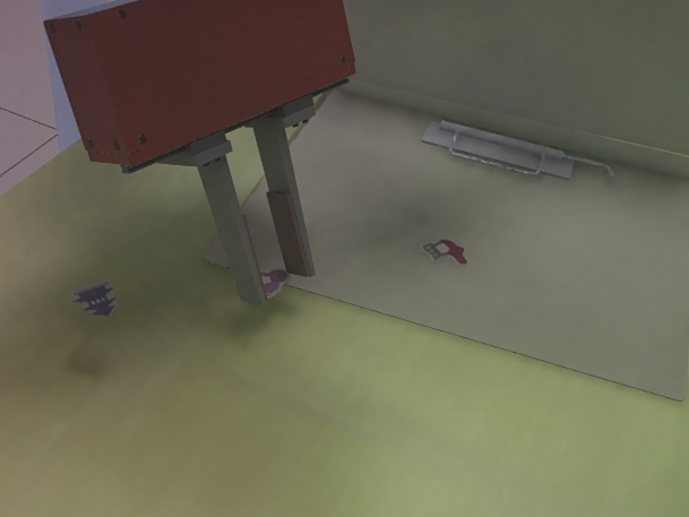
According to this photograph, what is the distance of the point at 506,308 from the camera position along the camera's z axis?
0.599m

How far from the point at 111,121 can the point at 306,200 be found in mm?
240

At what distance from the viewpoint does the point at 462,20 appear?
0.697 metres

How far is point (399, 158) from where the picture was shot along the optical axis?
0.716 meters

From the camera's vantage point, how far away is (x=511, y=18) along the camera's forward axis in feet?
2.236

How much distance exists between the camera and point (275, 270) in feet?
1.846

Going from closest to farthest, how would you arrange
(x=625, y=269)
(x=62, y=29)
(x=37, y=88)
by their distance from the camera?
(x=62, y=29), (x=625, y=269), (x=37, y=88)

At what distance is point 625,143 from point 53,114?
5.126 feet

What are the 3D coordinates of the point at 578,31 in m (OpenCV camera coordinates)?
(0.173, -0.168, 0.671)

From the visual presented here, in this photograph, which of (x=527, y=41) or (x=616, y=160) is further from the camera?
(x=616, y=160)

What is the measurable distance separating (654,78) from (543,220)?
136 millimetres

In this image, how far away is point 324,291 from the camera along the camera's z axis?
0.593 metres

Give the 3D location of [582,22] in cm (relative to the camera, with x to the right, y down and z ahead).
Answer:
(17.4, -17.3, 66.4)

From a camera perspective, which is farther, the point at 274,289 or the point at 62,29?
the point at 274,289

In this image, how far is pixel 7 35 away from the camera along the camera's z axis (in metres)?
2.246

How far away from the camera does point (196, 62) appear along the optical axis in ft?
1.516
